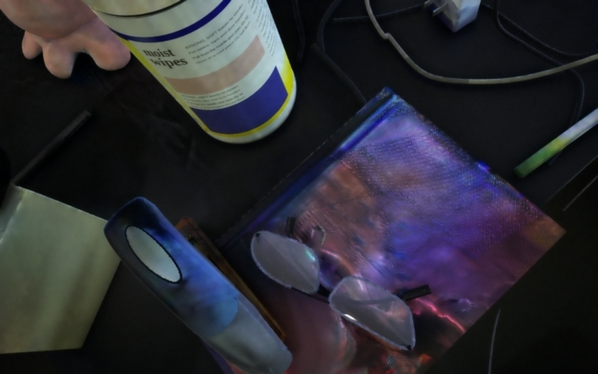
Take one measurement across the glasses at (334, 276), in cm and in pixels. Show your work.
Actual size ≈ 12.3 cm
Opposite edges: (253, 236), (412, 315)
Apparent size = √((412 - 253)² + (315 - 236)²) = 178 px
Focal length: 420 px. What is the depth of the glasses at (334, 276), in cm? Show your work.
Depth = focal length · actual size / apparent size = 420 · 12.3 / 178 = 29.0 cm
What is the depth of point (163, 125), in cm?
43.7
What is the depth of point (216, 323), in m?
0.249
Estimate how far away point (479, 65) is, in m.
0.388
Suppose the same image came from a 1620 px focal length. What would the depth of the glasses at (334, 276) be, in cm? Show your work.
Depth = focal length · actual size / apparent size = 1620 · 12.3 / 178 = 111.9 cm
